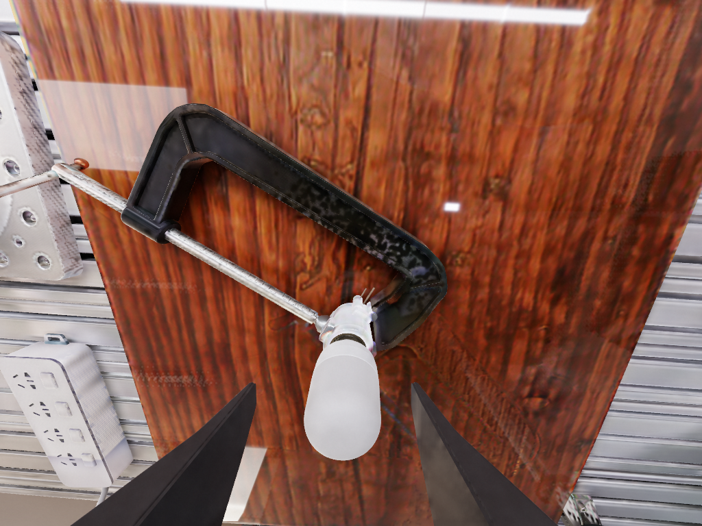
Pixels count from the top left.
[request] If you stretched a string from the white power strip @ (56, 397) straight to the white light bulb @ (347, 363), how long would it be (mm)? Answer in JSON.
[reply] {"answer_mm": 374}
[request] If you stretched a string from the bulb holder @ (341, 321) straight to pixel (340, 185), how long would it be (mm)? Answer in JSON.
[reply] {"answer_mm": 128}
[request] If you stretched a string from pixel (552, 348) straight to pixel (536, 92), how long would it be (mm)? Answer in JSON.
[reply] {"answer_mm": 263}
[request] If you stretched a string from pixel (568, 7) straight to pixel (696, 231), how long would it be (mm)? Answer in JSON.
[reply] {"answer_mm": 241}
